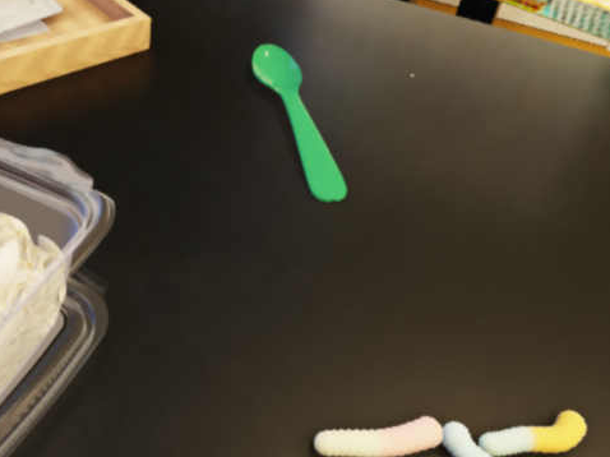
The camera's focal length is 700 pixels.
**depth from camera for pixel 462,207**
About 43.4 cm

**What distance is pixel 239,448 from the camera at?**
About 29.7 cm

**Camera-to-pixel 326,351 range?**
About 33.9 cm

**What's the camera's distance to pixel 430,169?**
About 45.5 cm

**Say how far pixel 494,406 is from pixel 340,32.**
About 33.8 cm

**Please compute the straight-line distance between pixel 239,448 and pixel 326,351.**
About 6.4 cm

**If you measured straight from pixel 462,207 to pixel 391,342 with a ruler, what would you get?**
About 12.0 cm

